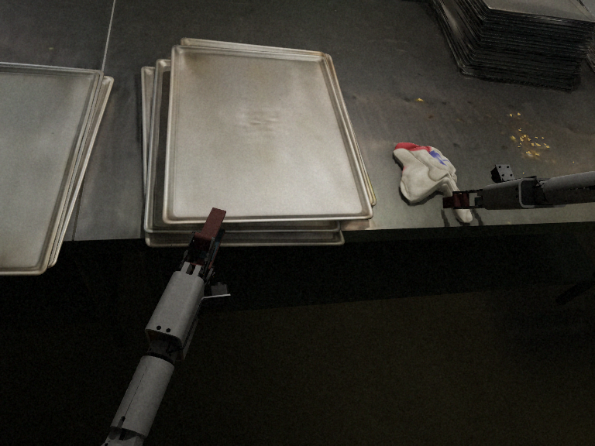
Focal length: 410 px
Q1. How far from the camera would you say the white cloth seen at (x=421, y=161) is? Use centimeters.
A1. 84.0 cm

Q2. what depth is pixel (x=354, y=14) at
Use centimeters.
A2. 122.1 cm

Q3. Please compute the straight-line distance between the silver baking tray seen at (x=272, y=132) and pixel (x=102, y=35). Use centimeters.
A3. 51.4 cm

